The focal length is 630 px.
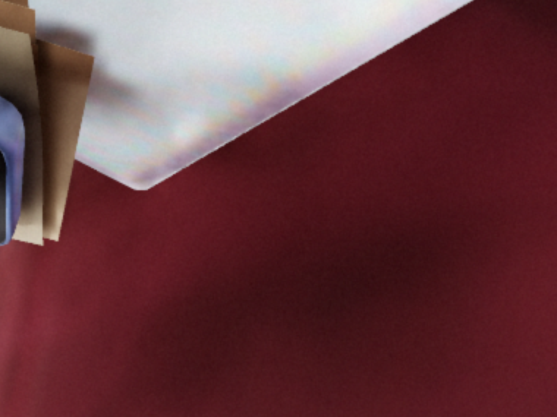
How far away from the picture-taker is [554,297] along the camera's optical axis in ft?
1.16

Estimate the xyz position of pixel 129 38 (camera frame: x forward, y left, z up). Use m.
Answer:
(0.201, 0.049, 0.056)

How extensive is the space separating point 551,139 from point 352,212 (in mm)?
145

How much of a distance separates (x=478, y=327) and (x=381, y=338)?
2.60 inches

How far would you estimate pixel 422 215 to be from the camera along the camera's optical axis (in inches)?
17.28

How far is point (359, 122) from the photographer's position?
1.700ft

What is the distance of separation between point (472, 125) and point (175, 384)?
1.057 ft

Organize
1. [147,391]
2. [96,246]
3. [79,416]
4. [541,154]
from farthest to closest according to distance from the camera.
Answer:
[96,246] → [79,416] → [147,391] → [541,154]

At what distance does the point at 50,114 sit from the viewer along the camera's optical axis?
0.16m

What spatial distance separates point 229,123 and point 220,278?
13.38 inches

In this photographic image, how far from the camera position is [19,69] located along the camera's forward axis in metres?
0.13

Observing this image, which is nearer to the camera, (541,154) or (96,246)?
(541,154)

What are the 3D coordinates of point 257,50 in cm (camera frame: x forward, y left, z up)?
(19.9, 0.7, 5.0)

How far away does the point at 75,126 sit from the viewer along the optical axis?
16.6 cm

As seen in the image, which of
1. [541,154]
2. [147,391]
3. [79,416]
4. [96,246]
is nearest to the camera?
[541,154]

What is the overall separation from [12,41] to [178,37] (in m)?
0.08

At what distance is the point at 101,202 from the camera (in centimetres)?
76.3

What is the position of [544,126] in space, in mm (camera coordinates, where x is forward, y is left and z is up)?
(400, -156, 49)

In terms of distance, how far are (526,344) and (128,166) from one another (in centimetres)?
23.2

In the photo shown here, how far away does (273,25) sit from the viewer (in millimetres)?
189

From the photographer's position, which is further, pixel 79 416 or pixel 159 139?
pixel 79 416

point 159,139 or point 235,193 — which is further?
point 235,193

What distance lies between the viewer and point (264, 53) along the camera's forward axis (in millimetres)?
200
